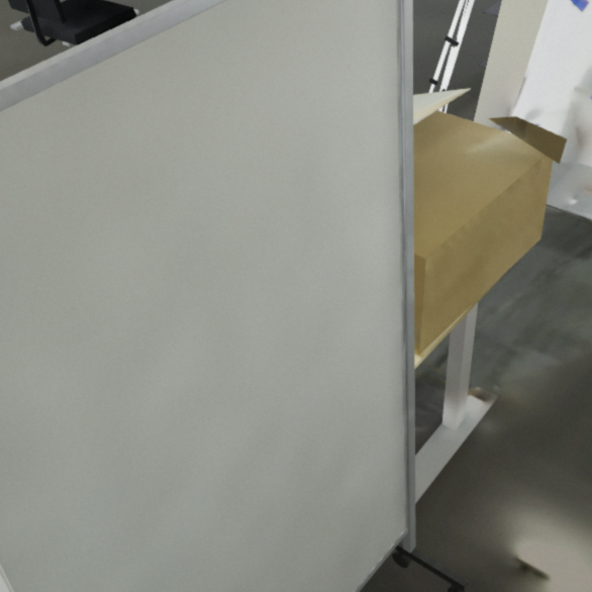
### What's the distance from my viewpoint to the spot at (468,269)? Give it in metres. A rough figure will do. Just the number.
2.2

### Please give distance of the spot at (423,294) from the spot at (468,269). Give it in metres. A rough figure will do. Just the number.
0.2

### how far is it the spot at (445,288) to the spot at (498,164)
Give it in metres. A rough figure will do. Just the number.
0.4

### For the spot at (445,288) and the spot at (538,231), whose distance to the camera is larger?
spot at (538,231)

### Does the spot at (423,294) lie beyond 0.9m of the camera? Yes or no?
yes

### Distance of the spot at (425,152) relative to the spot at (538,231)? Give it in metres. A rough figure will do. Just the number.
0.4

